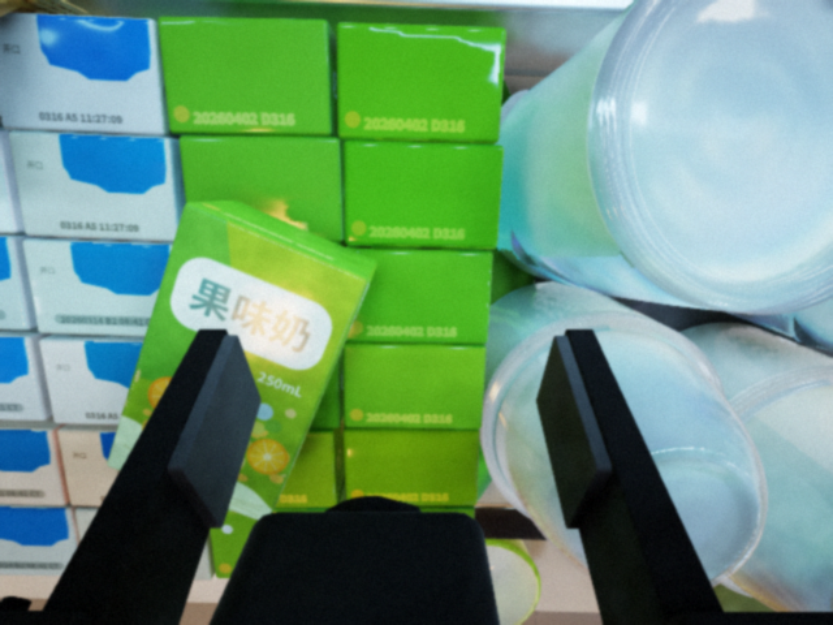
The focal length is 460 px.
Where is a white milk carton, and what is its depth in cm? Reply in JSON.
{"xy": [72, 205], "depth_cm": 19.0}
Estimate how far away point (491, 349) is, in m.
0.250
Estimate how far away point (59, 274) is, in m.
0.198
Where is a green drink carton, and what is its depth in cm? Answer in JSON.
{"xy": [436, 202], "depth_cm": 19.0}
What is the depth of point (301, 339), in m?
0.162
